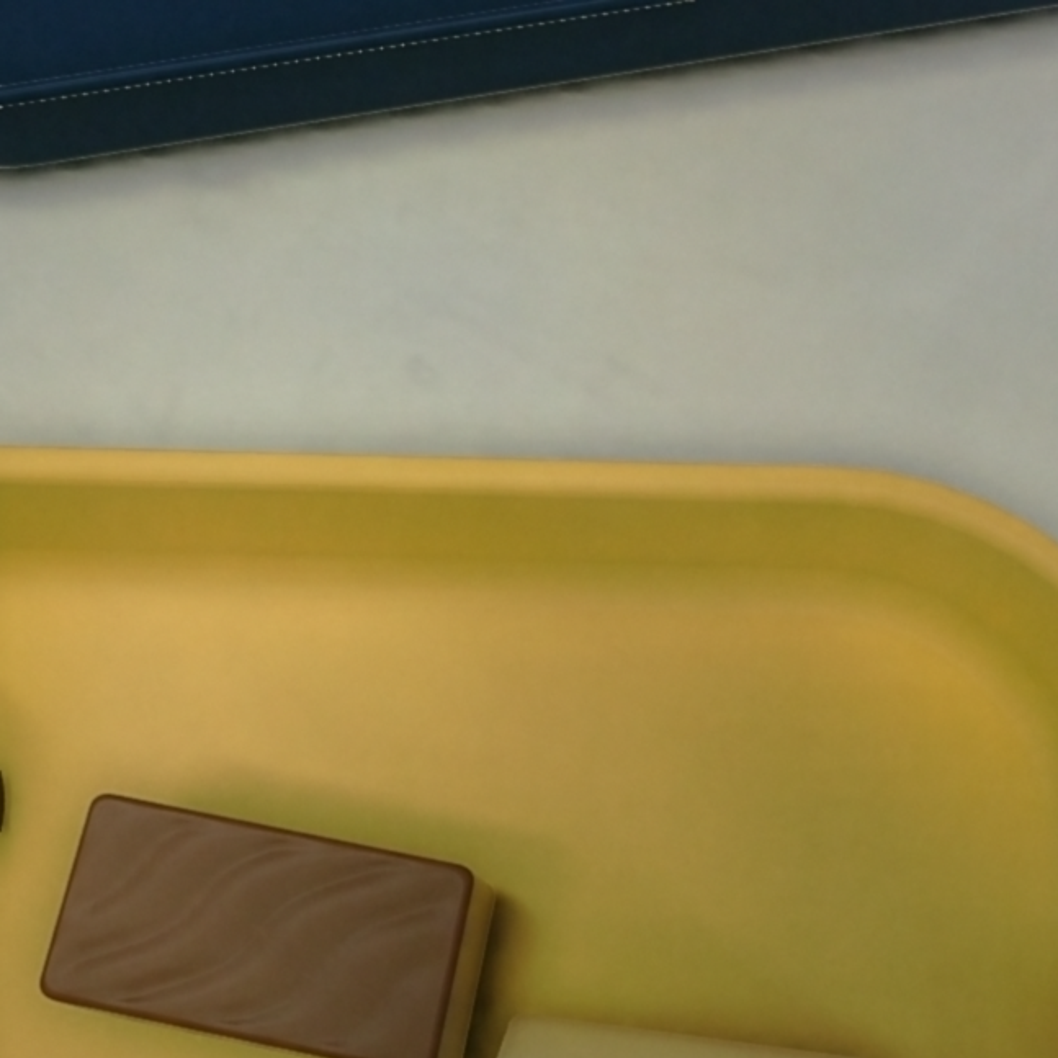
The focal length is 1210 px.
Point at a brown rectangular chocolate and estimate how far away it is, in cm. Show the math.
Pixel: (406, 950)
Edge pixels: (63, 894), (478, 981)
Size in pixels = √((478 - 63)² + (981 - 894)²) = 424 px
Actual size ≈ 3.6 cm
Depth = focal length · actual size / size in pixels = 1210 · 3.6 / 424 = 10.3 cm
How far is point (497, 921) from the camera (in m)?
0.119
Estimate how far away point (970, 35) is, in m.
0.146
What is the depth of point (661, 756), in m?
0.123
